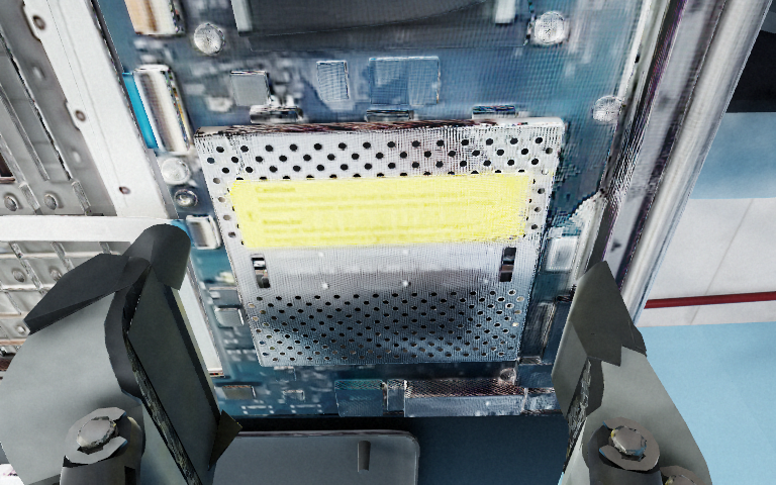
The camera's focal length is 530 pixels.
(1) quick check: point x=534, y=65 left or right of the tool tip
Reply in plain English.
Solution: Right, no doubt.
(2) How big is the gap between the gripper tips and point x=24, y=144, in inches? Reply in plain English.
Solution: It measures 3.5 in.
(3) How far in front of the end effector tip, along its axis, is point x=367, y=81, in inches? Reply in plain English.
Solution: 0.3 in along the approach axis.
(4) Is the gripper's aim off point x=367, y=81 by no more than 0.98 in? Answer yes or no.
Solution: no
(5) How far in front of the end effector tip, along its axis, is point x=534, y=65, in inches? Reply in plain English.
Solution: Approx. 0.3 in.
